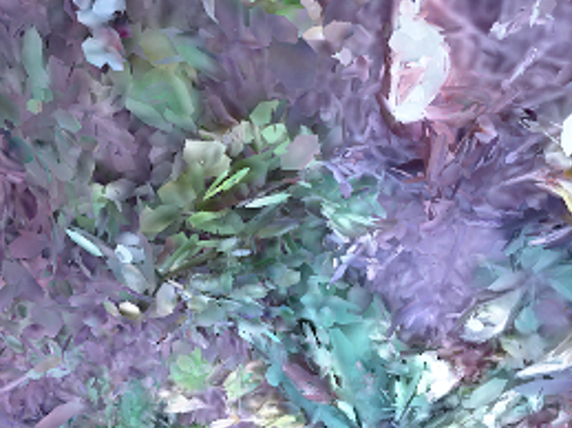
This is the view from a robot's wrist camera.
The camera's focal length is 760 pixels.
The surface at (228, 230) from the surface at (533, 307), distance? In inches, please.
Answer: 6.9 inches
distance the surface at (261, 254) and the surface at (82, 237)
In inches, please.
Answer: 3.7 inches
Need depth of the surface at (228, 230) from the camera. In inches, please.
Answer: 16.4 inches
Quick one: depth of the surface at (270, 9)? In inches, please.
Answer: 15.5 inches
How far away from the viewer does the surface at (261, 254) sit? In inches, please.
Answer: 16.8 inches
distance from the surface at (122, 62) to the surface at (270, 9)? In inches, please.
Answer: 3.0 inches
